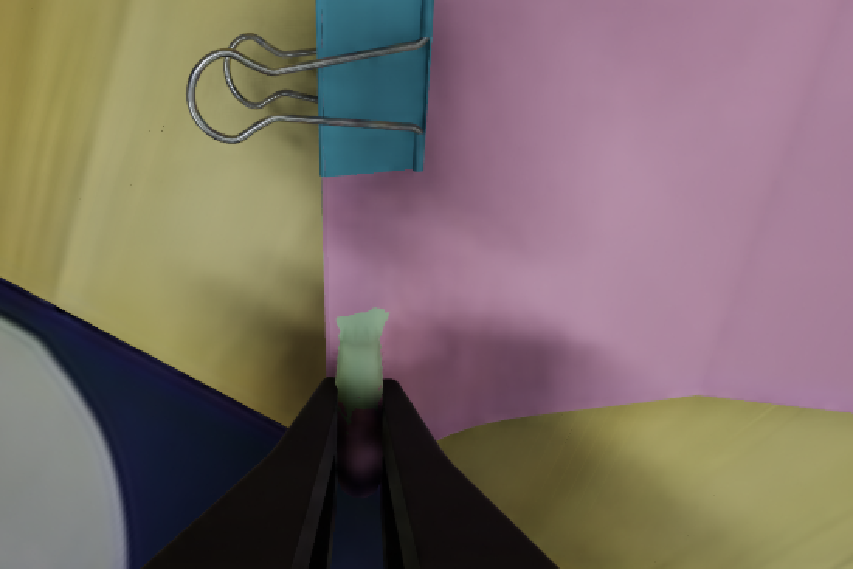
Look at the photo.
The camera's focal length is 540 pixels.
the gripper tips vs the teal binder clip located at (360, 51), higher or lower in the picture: Lower.
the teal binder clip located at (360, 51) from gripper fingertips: 70 mm.
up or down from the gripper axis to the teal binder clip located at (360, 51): Up.
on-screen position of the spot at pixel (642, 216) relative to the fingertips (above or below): Above.
